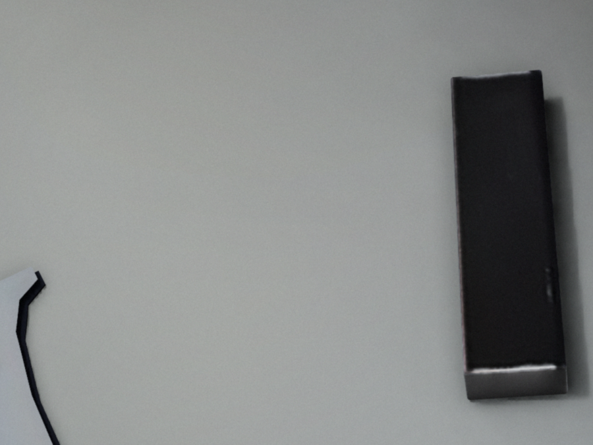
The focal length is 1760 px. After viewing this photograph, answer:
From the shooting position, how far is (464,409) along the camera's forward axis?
720mm

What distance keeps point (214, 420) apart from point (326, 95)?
17.7cm

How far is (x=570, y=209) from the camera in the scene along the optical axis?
2.523ft

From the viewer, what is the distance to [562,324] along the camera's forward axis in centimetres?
71.0

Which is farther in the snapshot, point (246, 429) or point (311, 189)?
point (311, 189)

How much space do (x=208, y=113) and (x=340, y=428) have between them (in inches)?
7.28

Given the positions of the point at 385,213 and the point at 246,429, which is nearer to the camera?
the point at 246,429

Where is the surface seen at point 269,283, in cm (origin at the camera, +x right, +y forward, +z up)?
(-1.2, 77.1, -2.7)

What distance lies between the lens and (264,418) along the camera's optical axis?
0.732m

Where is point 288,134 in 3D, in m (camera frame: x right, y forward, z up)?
(-0.004, 0.818, 0.041)

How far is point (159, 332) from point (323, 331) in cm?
7.2

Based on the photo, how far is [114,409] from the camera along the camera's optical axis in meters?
0.746

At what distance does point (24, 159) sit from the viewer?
32.86 inches

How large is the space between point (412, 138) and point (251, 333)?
12.3 cm

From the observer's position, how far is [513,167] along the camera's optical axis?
0.759 metres

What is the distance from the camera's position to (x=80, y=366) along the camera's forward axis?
2.498 feet

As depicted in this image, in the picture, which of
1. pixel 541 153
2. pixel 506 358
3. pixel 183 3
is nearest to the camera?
pixel 506 358
